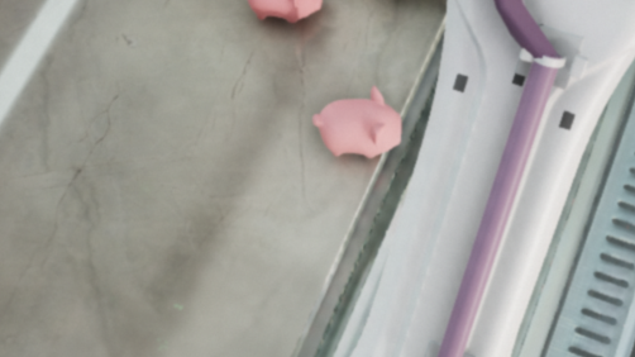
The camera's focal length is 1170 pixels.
In this picture, how far from the camera is the surface at <240, 215>? No need to be exact.

about 64 centimeters

Distance to the surface at <134, 104> exceeds distance to the surface at <542, 99> by how much? No need to be exact.

about 34 centimeters

What is the distance between the camera and the pink plastic toy located at <356, 136>? No need to be exact.

about 63 centimeters

Which of the surface at <482, 174> and the surface at <287, 44> is the camera farther from?

the surface at <287, 44>

How far back from the lens is the surface at <128, 290>? No need to be exact.

about 62 centimeters

Depth to the surface at <234, 193>, please. No need to be exact.

about 64 centimeters

How far are the pink plastic toy located at <356, 136> and the surface at <134, 104> from each other? No need to be exact.

about 13 centimeters

